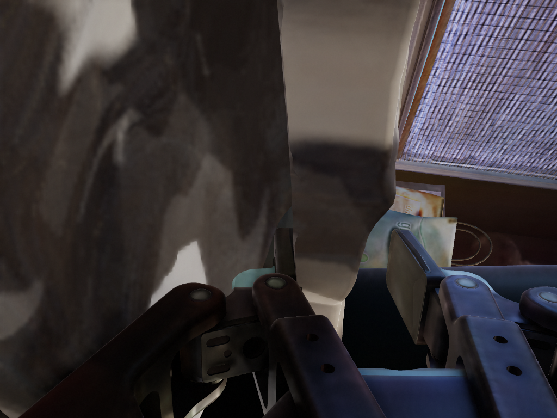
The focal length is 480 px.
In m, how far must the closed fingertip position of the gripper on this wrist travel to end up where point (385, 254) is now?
0.440

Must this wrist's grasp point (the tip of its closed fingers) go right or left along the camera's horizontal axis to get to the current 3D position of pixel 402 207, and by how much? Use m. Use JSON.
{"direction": "right", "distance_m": 0.143}

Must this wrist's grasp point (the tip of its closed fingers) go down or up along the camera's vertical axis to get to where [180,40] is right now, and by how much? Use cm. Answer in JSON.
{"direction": "up", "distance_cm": 5.5}

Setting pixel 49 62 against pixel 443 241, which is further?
pixel 443 241

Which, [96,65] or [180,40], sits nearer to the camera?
[96,65]

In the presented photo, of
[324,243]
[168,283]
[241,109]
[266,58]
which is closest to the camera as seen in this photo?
[324,243]

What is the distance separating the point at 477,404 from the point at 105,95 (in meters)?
0.088

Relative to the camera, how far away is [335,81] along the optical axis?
0.072 metres

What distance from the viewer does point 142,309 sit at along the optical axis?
0.126 m

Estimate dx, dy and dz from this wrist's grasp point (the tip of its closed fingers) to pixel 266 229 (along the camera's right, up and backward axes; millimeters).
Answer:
(-27, 4, -65)

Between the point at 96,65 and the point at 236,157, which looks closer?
the point at 96,65

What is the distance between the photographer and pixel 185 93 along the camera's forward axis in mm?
136

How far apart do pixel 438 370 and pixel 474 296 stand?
2.8 cm

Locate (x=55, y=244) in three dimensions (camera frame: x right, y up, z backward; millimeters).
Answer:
(-36, -6, -78)

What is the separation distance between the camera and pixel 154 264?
134 millimetres

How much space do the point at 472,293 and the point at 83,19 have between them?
0.102 metres

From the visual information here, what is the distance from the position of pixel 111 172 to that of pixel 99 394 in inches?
2.13

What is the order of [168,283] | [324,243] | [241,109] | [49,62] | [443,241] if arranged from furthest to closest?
[443,241]
[241,109]
[168,283]
[324,243]
[49,62]

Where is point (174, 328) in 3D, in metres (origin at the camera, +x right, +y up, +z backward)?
(-0.021, -0.025, -0.100)

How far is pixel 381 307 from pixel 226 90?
0.449ft

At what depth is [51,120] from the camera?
65 millimetres

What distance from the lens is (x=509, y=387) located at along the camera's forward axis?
0.081 meters

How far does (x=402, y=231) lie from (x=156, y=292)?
0.266ft

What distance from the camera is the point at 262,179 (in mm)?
226

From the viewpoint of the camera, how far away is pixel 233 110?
0.563 ft

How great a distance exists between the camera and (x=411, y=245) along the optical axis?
149 mm

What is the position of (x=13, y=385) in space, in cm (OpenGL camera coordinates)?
(-4.4, -3.0, -8.1)
